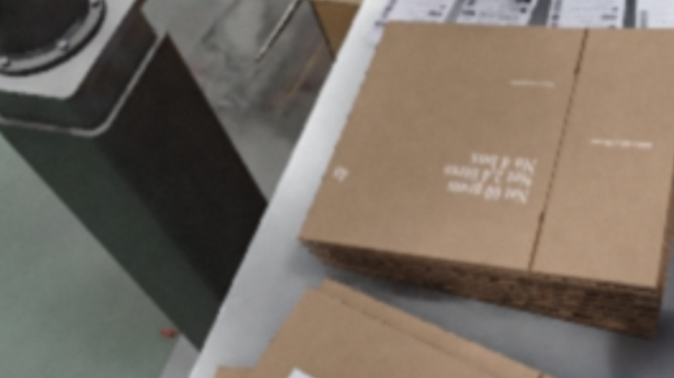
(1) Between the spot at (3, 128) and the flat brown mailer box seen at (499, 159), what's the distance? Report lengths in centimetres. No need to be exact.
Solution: about 55 centimetres
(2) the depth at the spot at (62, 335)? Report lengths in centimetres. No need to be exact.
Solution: about 182 centimetres
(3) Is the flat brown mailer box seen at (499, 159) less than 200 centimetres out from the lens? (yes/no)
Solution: yes
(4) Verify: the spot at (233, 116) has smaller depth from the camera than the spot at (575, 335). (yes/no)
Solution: no
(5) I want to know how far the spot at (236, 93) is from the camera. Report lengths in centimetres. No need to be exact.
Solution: about 207 centimetres
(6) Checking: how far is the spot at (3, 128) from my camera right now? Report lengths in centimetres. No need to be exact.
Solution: about 100 centimetres
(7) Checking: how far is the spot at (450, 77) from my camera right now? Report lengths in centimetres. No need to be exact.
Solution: about 83 centimetres
